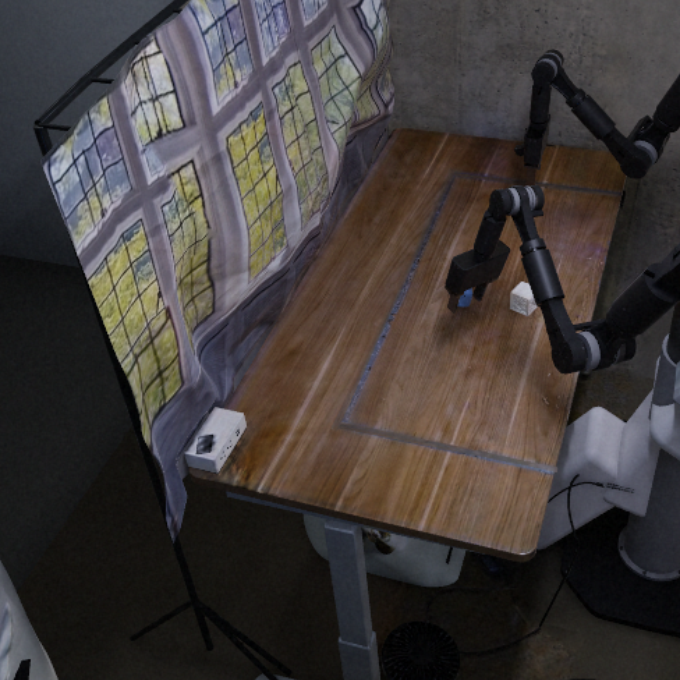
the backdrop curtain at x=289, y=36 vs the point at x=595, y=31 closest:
the backdrop curtain at x=289, y=36
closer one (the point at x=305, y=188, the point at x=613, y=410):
the point at x=305, y=188
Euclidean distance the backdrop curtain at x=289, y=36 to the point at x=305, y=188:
1.1 ft
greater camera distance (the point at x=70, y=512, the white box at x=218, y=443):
the point at x=70, y=512
